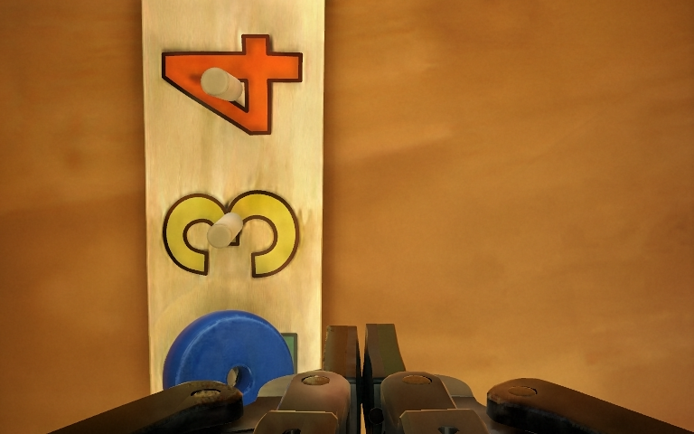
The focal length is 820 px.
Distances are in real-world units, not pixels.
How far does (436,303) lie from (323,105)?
73mm

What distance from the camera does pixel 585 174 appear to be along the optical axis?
25.9 centimetres

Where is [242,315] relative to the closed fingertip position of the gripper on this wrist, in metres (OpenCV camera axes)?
(-0.033, -0.007, 0.043)

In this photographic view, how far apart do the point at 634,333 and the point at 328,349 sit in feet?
0.451

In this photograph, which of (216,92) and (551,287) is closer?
(216,92)

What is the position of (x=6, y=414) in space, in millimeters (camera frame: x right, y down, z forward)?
(-111, 65, 270)

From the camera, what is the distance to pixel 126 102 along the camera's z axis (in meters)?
0.256

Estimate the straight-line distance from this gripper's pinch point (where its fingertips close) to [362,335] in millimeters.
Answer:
75

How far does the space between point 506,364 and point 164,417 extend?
0.528 feet

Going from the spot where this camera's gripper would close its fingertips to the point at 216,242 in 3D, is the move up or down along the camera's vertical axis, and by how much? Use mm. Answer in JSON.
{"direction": "up", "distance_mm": 28}

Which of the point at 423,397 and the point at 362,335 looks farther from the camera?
the point at 362,335

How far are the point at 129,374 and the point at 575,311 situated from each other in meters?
0.146

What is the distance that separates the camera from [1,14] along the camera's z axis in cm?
25.2

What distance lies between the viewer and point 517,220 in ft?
0.857

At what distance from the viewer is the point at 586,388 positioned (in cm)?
26.9

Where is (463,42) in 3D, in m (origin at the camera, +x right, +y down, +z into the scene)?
(0.036, -0.054, 0.253)

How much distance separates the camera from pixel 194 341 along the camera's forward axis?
0.226 meters

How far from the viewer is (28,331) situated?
266 millimetres

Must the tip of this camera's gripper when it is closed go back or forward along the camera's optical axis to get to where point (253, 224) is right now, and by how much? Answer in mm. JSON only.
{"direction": "forward", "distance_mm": 58}

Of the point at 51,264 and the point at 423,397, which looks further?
the point at 51,264

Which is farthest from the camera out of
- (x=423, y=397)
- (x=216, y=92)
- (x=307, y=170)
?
(x=307, y=170)

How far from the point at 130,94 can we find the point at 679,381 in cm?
19.8

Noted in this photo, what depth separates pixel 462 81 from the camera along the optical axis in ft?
0.836

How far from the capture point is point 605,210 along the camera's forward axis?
0.261 metres

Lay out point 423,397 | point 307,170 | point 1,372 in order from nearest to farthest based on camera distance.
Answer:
1. point 423,397
2. point 307,170
3. point 1,372

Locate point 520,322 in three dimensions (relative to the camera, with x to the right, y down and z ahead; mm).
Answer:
(56, 34, 266)

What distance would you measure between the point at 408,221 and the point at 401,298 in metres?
0.025
